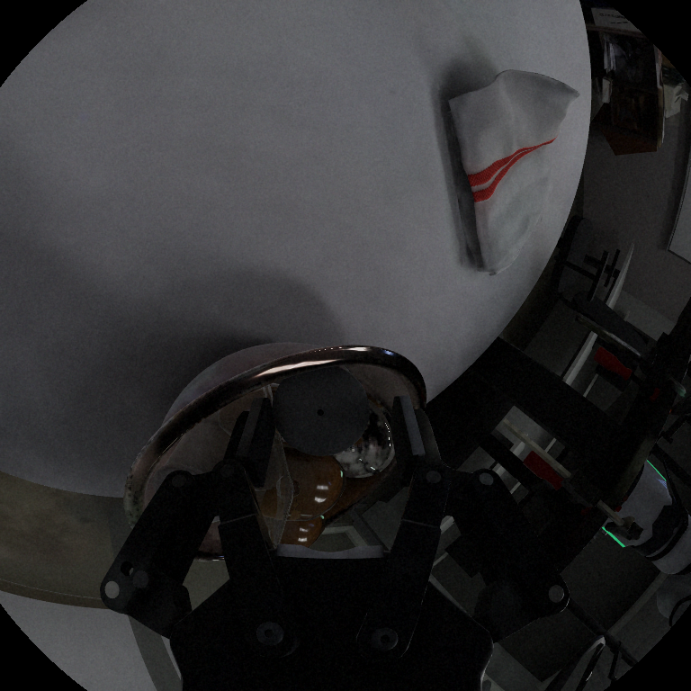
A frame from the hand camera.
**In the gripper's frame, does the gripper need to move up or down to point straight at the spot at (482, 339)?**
down

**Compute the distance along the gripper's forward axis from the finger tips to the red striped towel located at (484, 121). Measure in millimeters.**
105

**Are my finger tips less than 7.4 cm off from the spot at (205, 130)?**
No.

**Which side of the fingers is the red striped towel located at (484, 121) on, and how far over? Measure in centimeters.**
right: 10.3

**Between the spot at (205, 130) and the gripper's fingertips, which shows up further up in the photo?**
The spot at (205, 130).

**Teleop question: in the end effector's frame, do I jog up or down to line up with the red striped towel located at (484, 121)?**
up

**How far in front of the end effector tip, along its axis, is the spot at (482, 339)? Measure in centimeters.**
22.9

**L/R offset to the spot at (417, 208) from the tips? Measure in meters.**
right: 0.060

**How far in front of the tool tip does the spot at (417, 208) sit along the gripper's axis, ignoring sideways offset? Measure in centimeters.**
12.0

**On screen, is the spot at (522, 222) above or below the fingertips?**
Above.

